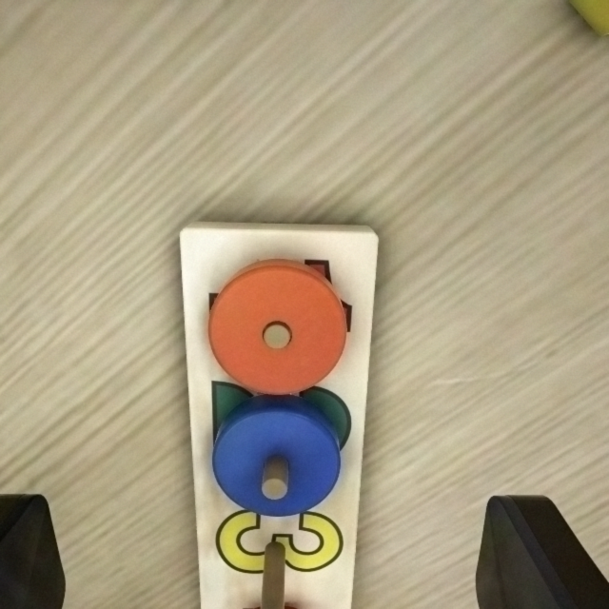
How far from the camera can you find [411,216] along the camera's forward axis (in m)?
0.138

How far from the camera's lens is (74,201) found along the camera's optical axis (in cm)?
13.5

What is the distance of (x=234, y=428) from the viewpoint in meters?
0.132

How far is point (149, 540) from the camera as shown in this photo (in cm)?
17.3

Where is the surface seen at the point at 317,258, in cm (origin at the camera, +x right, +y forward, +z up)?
(0.3, 12.9, 1.3)

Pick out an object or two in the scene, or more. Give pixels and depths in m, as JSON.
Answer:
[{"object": "blue ring", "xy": [290, 428], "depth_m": 0.133}, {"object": "orange ring", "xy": [250, 312], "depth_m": 0.122}]

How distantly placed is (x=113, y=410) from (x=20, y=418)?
0.031 meters

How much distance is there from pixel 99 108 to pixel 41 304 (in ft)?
0.200

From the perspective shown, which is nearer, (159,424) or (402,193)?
(402,193)

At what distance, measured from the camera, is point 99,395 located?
15.5 cm

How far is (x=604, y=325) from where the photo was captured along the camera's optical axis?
14.9 centimetres

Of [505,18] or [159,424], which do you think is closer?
[505,18]

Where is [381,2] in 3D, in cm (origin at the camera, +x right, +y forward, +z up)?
(2.0, 12.1, 7.7)

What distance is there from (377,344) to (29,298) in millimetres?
108

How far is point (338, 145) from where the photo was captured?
0.131m

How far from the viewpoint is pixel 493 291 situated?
145 millimetres

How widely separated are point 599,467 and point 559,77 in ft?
0.421
